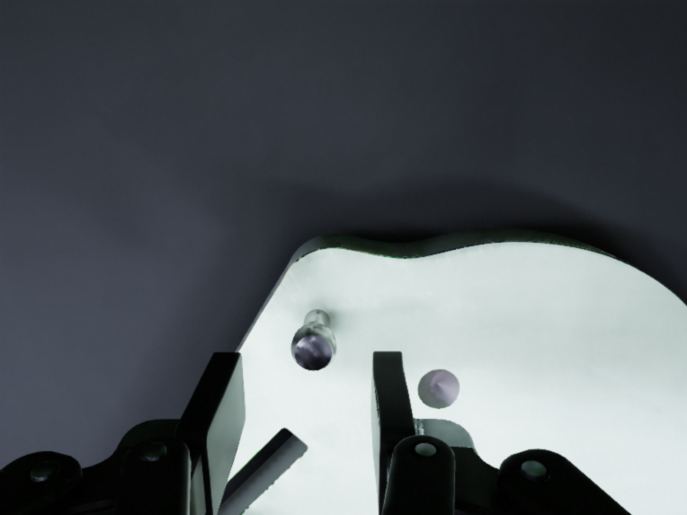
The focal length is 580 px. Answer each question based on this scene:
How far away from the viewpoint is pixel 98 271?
0.634 feet

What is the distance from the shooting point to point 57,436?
0.678 ft

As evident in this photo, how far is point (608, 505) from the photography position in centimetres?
9.3

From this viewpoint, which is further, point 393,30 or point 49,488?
point 393,30

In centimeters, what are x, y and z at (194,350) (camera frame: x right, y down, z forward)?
(-5.1, 3.2, 19.9)

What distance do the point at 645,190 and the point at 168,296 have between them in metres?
0.161

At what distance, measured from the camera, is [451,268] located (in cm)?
17.1

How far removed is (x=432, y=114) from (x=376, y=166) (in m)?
0.024

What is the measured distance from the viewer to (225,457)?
0.429 ft

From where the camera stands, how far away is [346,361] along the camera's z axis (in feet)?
0.581

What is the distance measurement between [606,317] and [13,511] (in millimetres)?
157

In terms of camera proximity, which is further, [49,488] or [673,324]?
[673,324]

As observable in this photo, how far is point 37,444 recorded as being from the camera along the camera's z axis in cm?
20.7

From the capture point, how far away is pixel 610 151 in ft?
0.606

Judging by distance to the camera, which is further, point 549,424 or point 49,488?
point 549,424

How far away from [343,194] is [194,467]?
0.102m

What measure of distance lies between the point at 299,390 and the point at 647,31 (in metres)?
0.154

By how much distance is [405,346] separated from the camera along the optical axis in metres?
0.176

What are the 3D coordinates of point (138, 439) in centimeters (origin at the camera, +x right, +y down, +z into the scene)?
(-4.2, 3.7, 11.8)

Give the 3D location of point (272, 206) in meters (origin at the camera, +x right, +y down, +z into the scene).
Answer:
(-0.023, -0.017, 0.188)

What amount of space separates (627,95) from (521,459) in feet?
0.425
